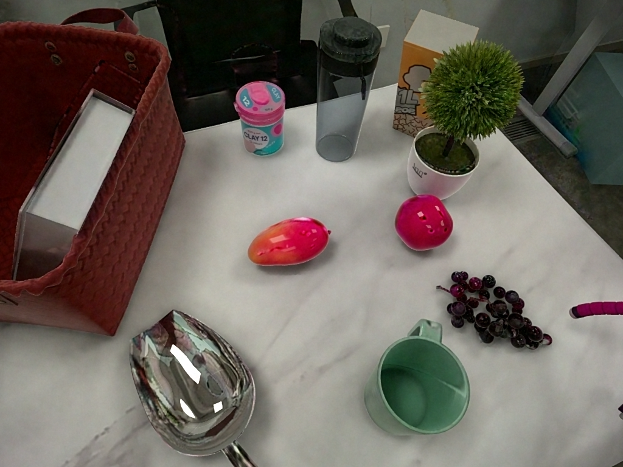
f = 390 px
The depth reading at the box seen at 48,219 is 13.2 in.
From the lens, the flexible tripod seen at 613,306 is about 17.1 in away.
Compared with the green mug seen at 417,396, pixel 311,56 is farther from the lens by 31.9 in.
